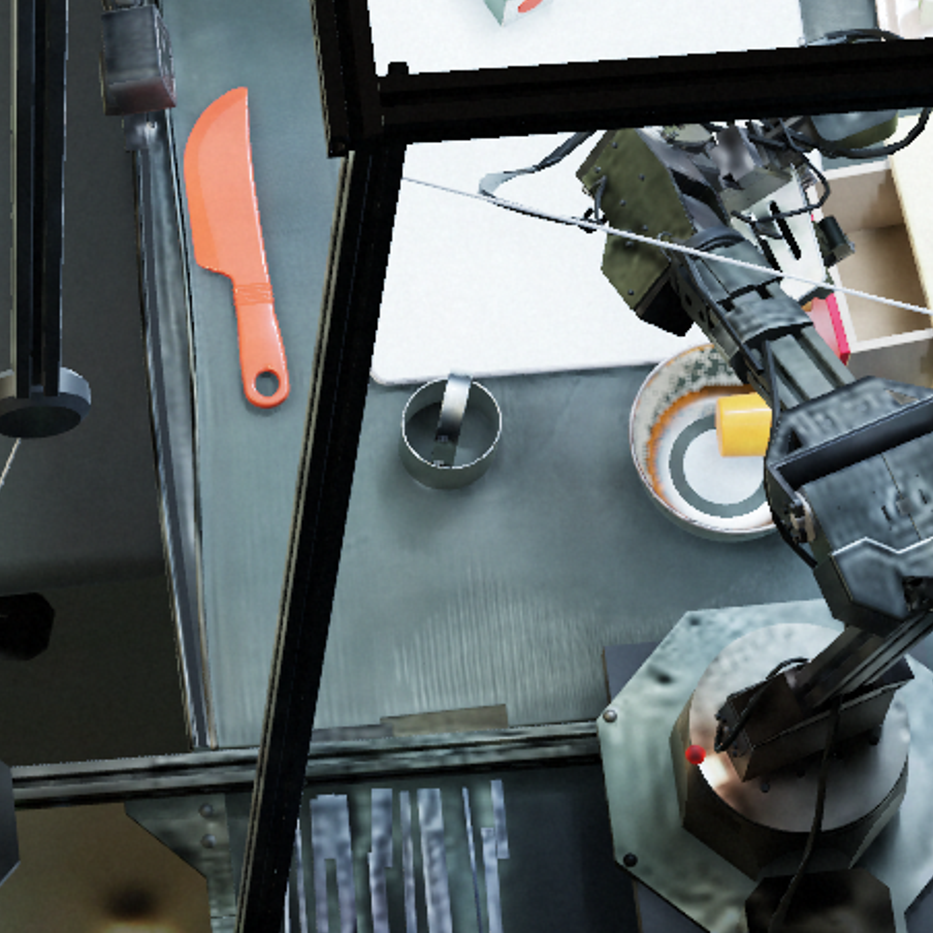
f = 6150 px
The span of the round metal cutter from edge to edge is 0.2 feet.
